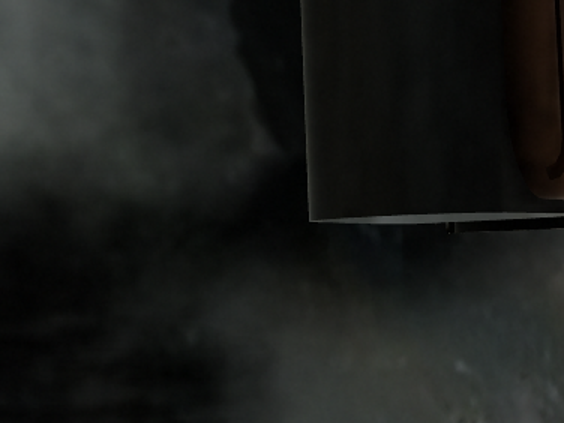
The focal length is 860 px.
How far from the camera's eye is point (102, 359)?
0.147m

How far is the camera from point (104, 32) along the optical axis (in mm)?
158

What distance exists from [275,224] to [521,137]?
0.124m

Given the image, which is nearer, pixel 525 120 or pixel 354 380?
pixel 525 120

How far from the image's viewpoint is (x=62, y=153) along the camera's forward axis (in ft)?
0.493

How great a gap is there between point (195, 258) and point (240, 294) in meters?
0.011

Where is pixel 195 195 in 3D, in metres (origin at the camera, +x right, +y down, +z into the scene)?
(-0.016, -0.003, 0.161)

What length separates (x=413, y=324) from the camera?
17.9 centimetres

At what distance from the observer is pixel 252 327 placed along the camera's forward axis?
0.529 feet

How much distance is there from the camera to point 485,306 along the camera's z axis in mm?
189

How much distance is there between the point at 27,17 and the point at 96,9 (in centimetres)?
1.3

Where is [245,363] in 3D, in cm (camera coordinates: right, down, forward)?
(-0.7, 2.8, 15.9)

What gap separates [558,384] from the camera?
0.195 metres

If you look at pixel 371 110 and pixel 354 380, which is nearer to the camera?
pixel 371 110

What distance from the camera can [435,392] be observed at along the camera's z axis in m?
0.178

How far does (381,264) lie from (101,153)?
0.062 metres

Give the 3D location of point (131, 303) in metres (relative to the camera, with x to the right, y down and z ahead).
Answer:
(-0.026, 0.016, 0.151)

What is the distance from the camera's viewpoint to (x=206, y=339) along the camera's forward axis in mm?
156

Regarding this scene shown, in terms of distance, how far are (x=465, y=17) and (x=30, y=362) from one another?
0.115 meters
